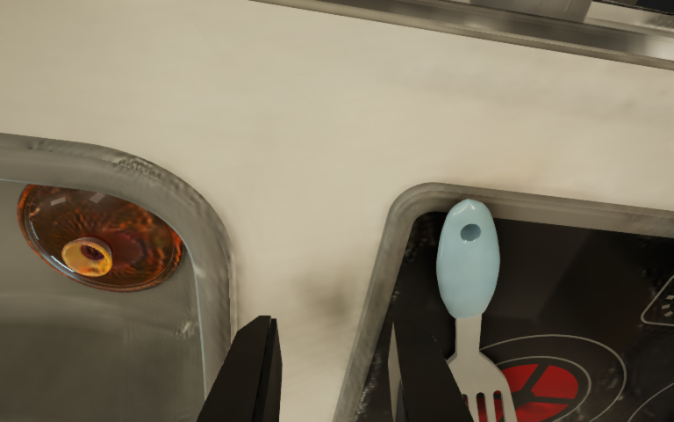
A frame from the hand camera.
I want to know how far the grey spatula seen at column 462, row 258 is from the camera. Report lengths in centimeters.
12.2 cm.
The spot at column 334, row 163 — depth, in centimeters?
11.9 cm.
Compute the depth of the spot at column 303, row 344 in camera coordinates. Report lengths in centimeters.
16.7 cm.
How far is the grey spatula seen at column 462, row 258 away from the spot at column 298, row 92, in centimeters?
6.9 cm.
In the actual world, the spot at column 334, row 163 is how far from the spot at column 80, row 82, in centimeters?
7.1 cm.
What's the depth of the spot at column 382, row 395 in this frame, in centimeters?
18.2 cm.
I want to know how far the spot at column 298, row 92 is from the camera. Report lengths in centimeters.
10.7 cm.
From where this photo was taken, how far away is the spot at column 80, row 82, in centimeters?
10.5 cm.
